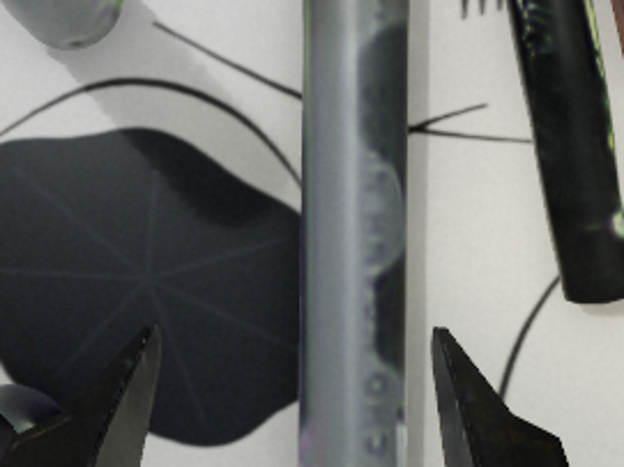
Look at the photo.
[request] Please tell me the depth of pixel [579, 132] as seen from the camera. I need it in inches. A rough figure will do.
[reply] Approximately 8 inches
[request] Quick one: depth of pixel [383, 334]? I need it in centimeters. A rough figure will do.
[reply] Approximately 18 centimeters
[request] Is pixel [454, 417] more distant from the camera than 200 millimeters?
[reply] No
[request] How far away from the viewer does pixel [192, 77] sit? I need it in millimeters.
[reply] Approximately 207 millimeters
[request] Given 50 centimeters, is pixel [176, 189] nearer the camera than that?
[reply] Yes
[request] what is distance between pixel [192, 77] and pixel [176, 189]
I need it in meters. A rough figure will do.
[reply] Approximately 0.03 meters
